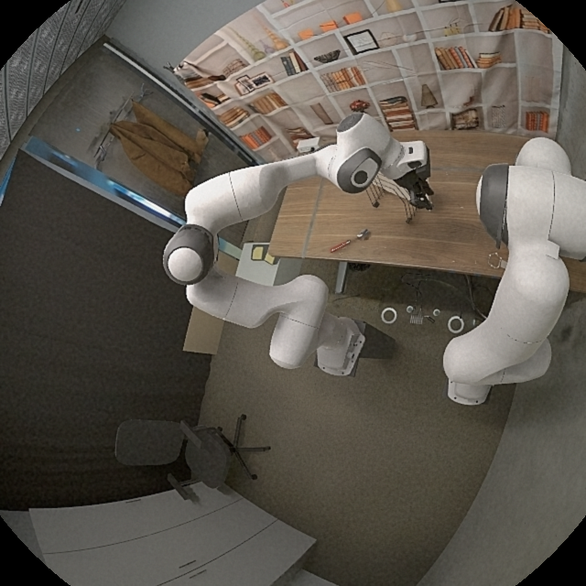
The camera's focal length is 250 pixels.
Point x=330, y=459 farther than point x=256, y=124 by? Reply in plain English.
Answer:
From the camera, point x=330, y=459 is more distant than point x=256, y=124 by 16.8 inches.
Looking at this photo, what's the depth of point x=472, y=486? Reply in plain English.
Answer:
In camera coordinates, point x=472, y=486 has a depth of 40.8 inches.
Point x=554, y=193 vs point x=268, y=115: is the first one nearer the camera? Yes or no?
Answer:
yes
Is point x=467, y=446 out past 80 inches from the camera? Yes or no?
Answer:
no
Looking at this photo, what's the depth of point x=306, y=105? Reply in plain English.
Answer:
The z-distance from the camera to point x=306, y=105 is 39.5 inches.
